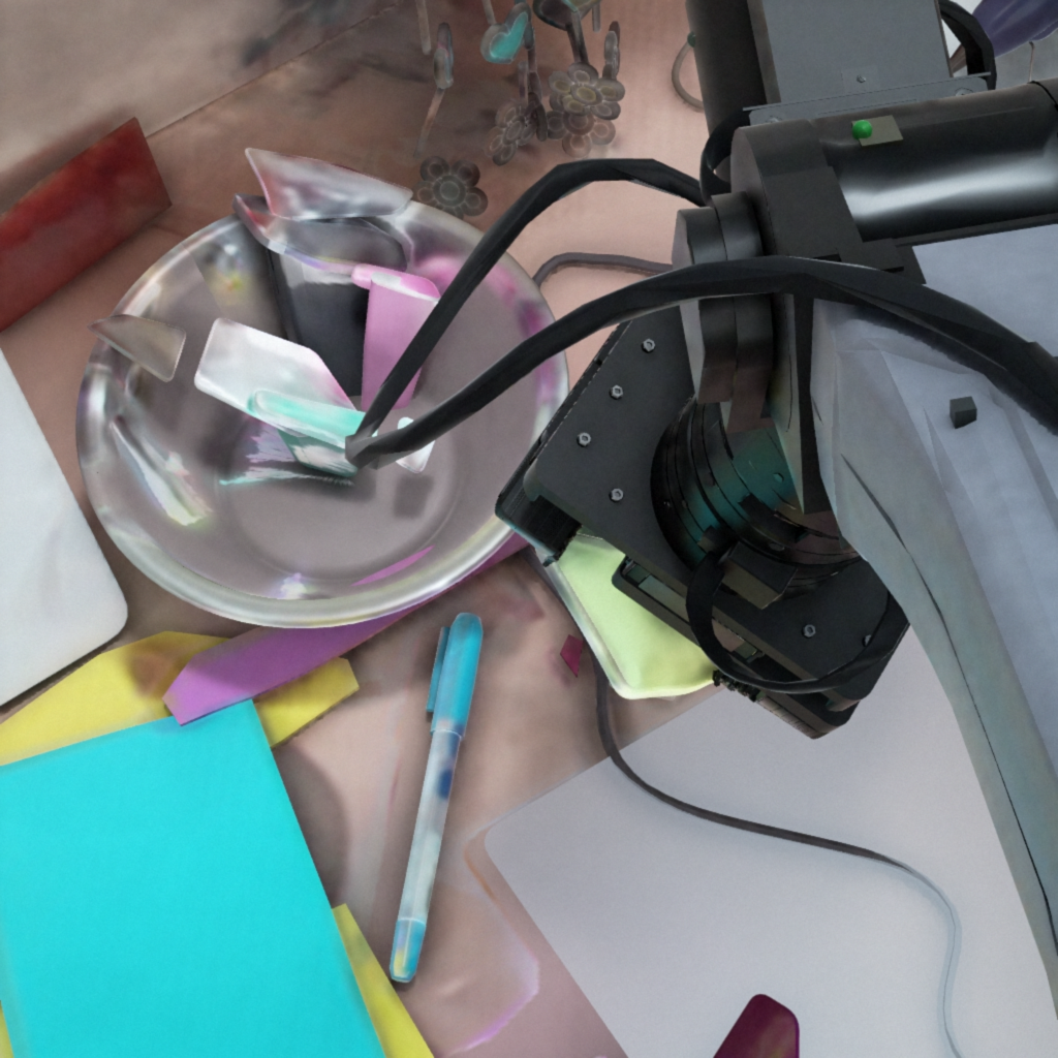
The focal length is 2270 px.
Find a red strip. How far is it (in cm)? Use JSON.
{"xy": [115, 211], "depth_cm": 85.5}
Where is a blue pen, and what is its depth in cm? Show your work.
Position in the image: (463, 635)
Edges: (395, 980), (466, 612)
Span in the image = √((466 − 395)² + (980 − 612)²) = 375 px
Physical span ≈ 12.8 cm
Depth = focal length × physical span ÷ span in the image = 2270 × 12.8 ÷ 375 = 77.5 cm
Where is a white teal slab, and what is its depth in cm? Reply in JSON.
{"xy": [249, 380], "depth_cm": 77.3}
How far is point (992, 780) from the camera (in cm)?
33.8
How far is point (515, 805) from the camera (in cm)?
74.2
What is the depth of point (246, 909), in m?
0.723
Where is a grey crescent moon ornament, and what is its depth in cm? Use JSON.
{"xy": [572, 97], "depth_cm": 84.1}
